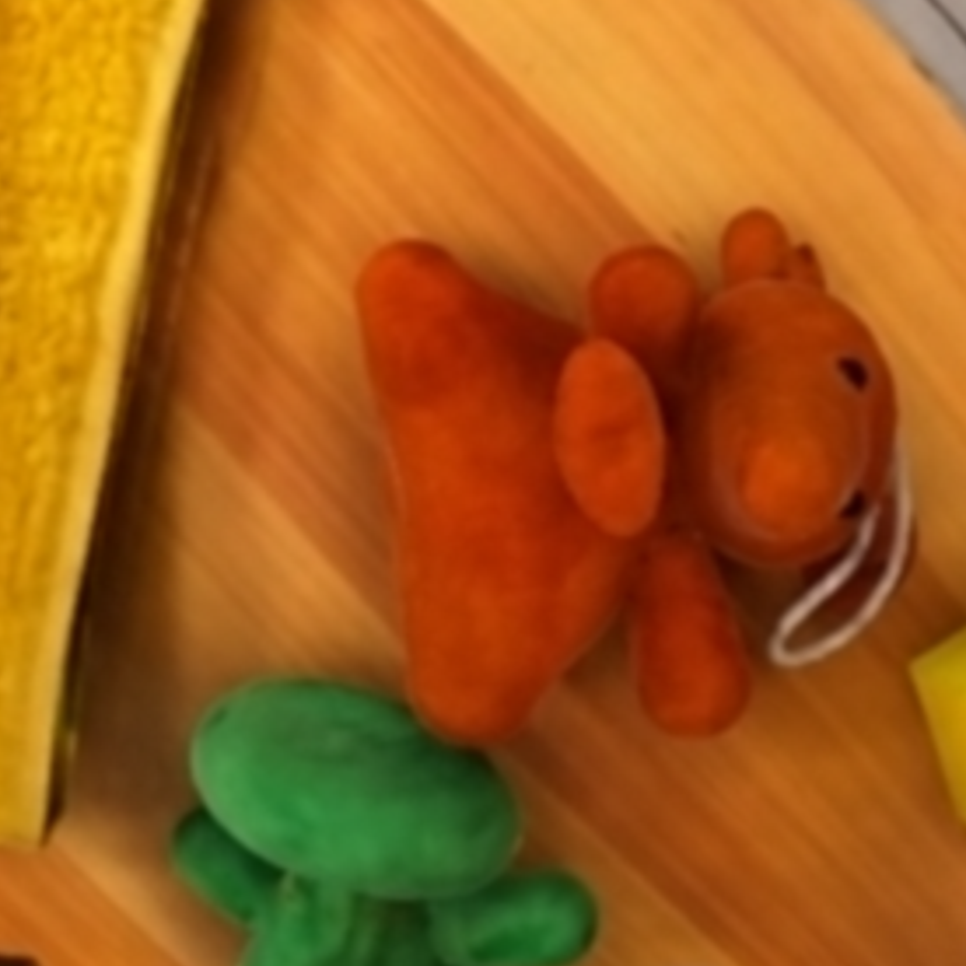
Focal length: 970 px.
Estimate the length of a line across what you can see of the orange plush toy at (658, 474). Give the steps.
Real span ≈ 5.9 cm
Edges: (385, 512), (902, 441)
Span in pixels = √((902 - 385)² + (512 - 441)²) = 522 px
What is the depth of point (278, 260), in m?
0.126
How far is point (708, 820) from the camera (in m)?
0.121
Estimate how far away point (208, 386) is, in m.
0.125
